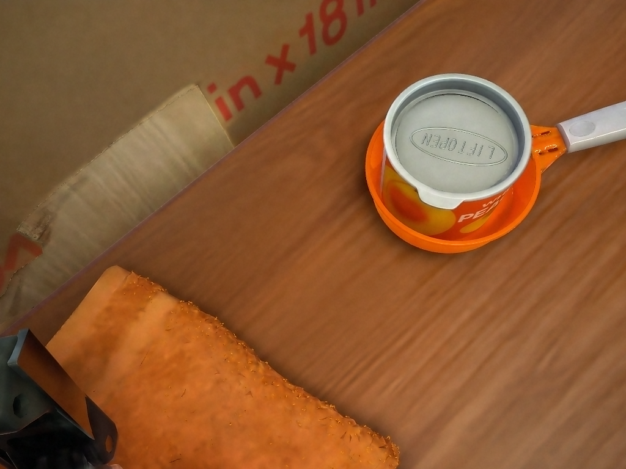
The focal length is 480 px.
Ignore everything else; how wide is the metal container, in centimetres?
The metal container: about 6.6 cm.

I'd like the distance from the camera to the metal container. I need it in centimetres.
About 22.6 cm.

